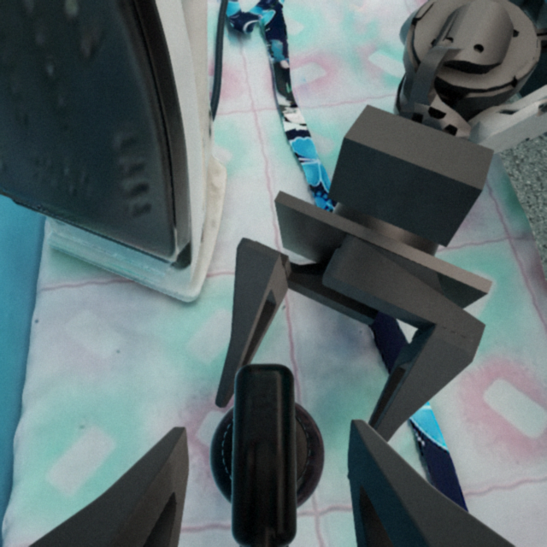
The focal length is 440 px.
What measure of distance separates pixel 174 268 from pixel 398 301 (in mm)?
150

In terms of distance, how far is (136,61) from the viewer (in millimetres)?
159

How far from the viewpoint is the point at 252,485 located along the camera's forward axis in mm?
109

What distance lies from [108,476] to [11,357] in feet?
0.44

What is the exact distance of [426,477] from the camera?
0.25m

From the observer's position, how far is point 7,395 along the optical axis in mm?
313

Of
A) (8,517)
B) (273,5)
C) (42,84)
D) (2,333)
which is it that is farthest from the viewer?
(273,5)

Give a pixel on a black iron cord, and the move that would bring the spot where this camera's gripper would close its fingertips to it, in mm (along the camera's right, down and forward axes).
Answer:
[214,109], offset (-47, -176, 245)

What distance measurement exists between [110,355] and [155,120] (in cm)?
16.7

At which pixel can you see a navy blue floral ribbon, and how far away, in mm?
[274,45], 406 mm

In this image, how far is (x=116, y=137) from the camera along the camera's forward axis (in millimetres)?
188

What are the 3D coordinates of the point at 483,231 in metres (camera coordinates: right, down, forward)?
(0.155, -0.031, 0.322)

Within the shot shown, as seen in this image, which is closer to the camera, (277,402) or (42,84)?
(277,402)

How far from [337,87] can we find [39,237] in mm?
298

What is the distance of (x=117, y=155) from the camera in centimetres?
19.5

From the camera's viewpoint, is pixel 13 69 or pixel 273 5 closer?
pixel 13 69

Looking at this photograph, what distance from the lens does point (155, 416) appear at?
265 mm

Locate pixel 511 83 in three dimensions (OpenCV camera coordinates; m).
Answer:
(0.118, -0.094, 0.217)

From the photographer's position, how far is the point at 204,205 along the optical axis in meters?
0.29
